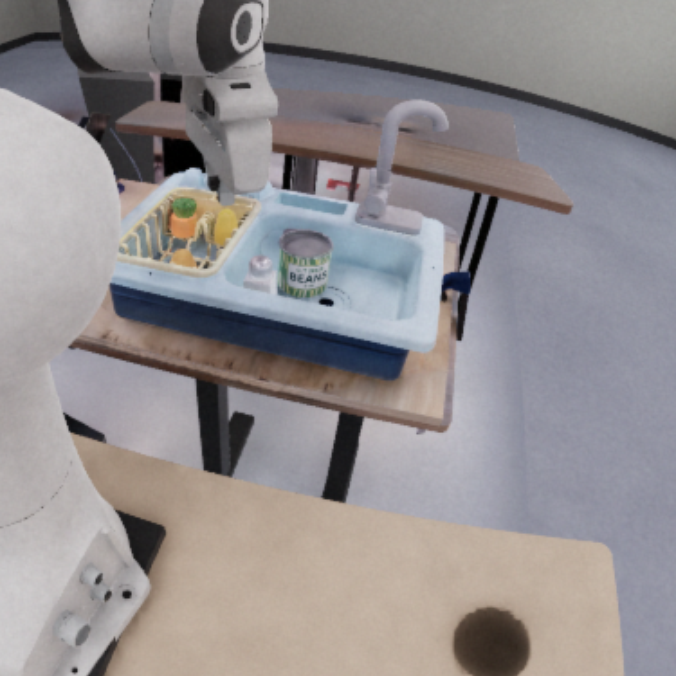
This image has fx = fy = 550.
**What's the camera's distance to point [251, 296] in centimeters? Digits only.**
55.2

**Camera-to-point [166, 240] range in centimeters? Digits only.**
70.5

**what depth is the yellow dish rack at [240, 208] at
Report lengths in centimeters. Digits only.**
68.5

**Give me the depth of the blue sink at [397, 283]. Report lengths in centimeters. Digits only.**
69.8

**In the actual world, the blue sink at [397, 283] is how far from the yellow dish rack at [240, 208] in centimeters? Digits only.**
22.3

